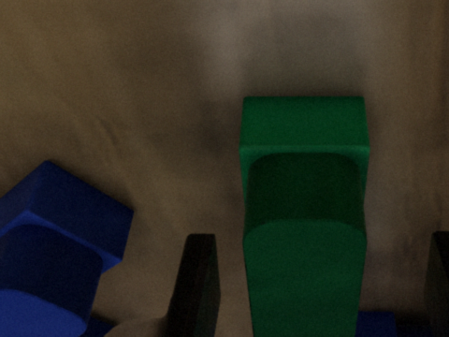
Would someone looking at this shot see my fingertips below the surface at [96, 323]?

No.

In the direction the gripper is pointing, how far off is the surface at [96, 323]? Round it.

About 2 inches.

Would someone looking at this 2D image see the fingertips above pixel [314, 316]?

Yes.

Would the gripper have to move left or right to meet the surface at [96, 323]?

Left.

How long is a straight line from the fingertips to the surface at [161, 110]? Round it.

About 2 inches.

